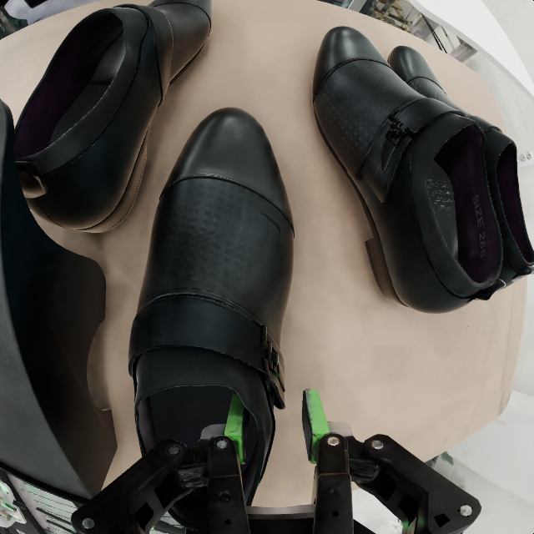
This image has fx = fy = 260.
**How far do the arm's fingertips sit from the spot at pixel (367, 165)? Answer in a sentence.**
From the end effector fingertips to the spot at pixel (367, 165) it is 158 mm.

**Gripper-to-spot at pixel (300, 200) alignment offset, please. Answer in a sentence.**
Along its own axes, the gripper should go toward the spot at pixel (300, 200) by 21 mm right and 120 mm up.

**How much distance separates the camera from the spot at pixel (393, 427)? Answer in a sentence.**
The z-distance from the camera to the spot at pixel (393, 427) is 212 mm.

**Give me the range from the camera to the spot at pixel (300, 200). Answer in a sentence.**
The range from the camera to the spot at pixel (300, 200) is 194 mm.

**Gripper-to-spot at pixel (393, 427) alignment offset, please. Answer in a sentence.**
Lining the jaws up with the spot at pixel (393, 427) requires a translation of 126 mm right and 98 mm down.

